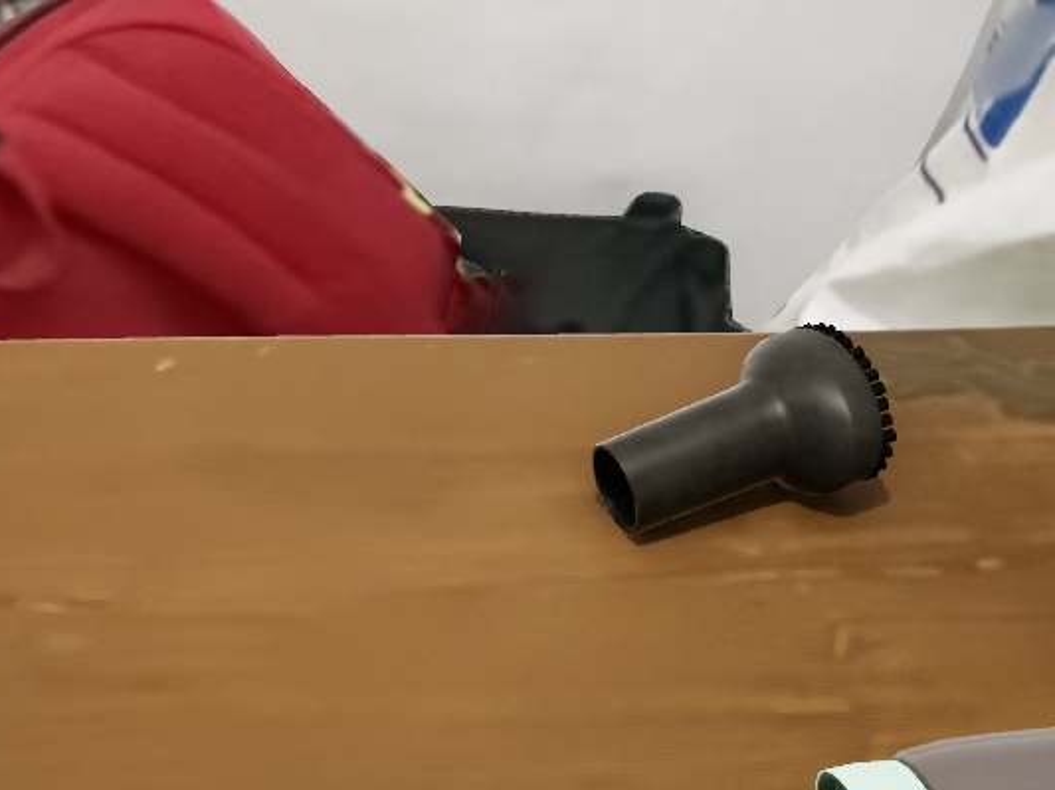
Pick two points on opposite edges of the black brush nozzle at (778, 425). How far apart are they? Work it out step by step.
Physical size ~ 10.0 cm
Edge pixels: (602, 499), (881, 382)
Size in pixels = sqrt((881 - 602)**2 + (499 - 382)**2) = 303 px
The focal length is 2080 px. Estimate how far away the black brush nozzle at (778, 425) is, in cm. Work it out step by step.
Depth = focal length * physical size / size in pixels = 2080 * 10.0 / 303 = 68.6 cm
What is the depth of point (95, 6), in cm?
99.2
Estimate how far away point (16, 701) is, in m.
0.627
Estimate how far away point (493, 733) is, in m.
0.613
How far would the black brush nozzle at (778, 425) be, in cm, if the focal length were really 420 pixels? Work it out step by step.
Depth = focal length * physical size / size in pixels = 420 * 10.0 / 303 = 13.9 cm
